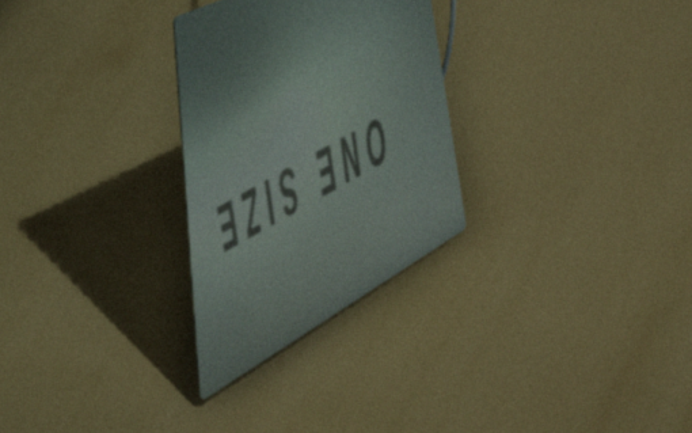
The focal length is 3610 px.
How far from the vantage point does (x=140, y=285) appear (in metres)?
0.654

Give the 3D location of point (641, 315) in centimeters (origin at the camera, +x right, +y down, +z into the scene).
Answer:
(5.3, 1.8, 65.3)

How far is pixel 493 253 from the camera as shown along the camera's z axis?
0.660 meters

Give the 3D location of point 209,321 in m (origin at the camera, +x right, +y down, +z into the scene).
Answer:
(-0.024, 0.018, 0.634)

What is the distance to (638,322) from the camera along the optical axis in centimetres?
65.3

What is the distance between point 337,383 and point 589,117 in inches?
2.93

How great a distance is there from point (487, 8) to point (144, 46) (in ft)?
0.216

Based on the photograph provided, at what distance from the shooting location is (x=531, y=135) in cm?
67.4

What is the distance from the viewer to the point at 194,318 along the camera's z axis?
0.632 metres

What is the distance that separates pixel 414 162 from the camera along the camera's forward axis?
648mm

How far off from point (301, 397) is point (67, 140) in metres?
0.070

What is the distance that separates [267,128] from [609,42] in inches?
3.48

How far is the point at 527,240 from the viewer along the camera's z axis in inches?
26.03

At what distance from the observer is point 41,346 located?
647mm

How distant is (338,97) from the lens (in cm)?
63.3

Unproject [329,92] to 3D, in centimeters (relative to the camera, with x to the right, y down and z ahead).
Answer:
(-0.3, -2.2, 63.1)
